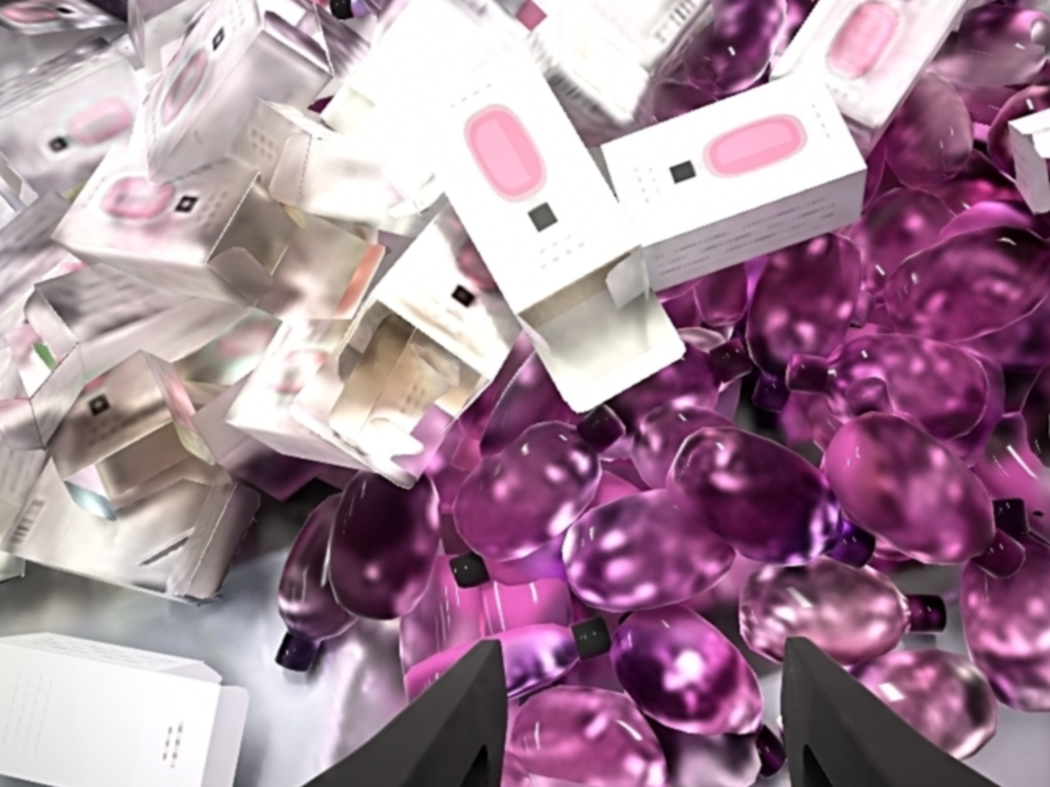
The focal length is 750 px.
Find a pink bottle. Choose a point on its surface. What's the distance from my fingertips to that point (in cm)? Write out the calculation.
Where the fingertips would meet: pixel (643, 672), depth ~ 11.2 cm
Pink bottle: pixel (933, 515), depth ~ 24.3 cm
Forward = object depth - fingertip depth = 24.3 - 11.2 = 13.1 cm
Right of the fingertips ~ 10.0 cm
Down from the fingertips ~ -0.9 cm
Distance = sqrt(forward**2 + right**2 + down**2) = sqrt(13.1**2 + 10.0**2 + (-0.9)**2) = 16.5 cm
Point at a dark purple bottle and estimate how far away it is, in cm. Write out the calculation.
Pixel: (797, 507)
Opposite edges: (683, 442), (857, 569)
Span in pixels = sqrt((857 - 683)**2 + (569 - 442)**2) = 215 px
Physical span ~ 7.4 cm
Distance = focal length * physical span / span in pixels = 750 * 7.4 / 215 = 25.8 cm
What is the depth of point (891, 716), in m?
0.080
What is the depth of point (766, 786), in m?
0.274
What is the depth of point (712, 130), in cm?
25.8
